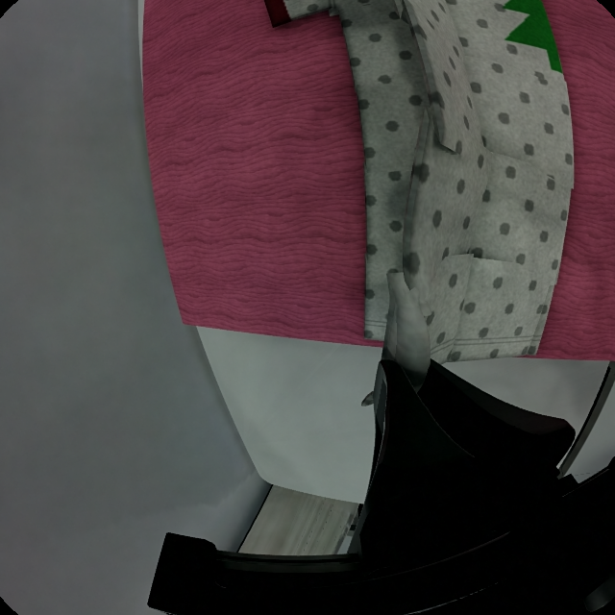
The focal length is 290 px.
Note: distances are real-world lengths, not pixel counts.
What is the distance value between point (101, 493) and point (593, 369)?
649 mm

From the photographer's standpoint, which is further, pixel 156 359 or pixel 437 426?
pixel 156 359

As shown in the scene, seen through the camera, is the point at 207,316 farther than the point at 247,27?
Yes

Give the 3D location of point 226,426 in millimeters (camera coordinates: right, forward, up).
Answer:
(-158, 519, -231)

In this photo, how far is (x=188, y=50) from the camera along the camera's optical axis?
181 millimetres

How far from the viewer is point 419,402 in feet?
0.255

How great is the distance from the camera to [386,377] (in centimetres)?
9.6

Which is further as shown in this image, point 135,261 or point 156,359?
point 156,359

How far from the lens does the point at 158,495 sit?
0.344 metres

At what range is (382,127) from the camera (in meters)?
0.166

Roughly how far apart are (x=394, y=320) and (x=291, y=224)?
143mm

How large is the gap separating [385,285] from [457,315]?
0.065 meters

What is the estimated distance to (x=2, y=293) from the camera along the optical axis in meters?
0.177

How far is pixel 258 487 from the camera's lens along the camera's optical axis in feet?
1.978

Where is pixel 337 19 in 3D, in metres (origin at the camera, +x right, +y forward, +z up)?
(0.022, 0.139, 0.213)

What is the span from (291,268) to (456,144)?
0.544 ft

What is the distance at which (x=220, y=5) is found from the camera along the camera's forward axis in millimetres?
152
